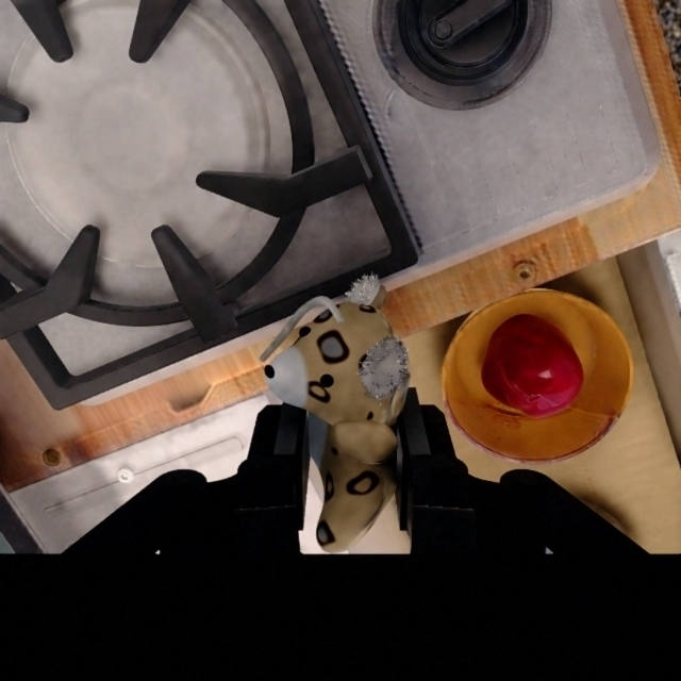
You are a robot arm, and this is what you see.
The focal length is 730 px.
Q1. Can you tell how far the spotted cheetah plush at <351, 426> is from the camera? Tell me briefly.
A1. It's 175 mm away.

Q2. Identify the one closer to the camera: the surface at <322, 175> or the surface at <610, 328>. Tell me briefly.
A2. The surface at <322, 175> is closer.

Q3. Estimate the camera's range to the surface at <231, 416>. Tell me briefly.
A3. 267 mm, roughly.

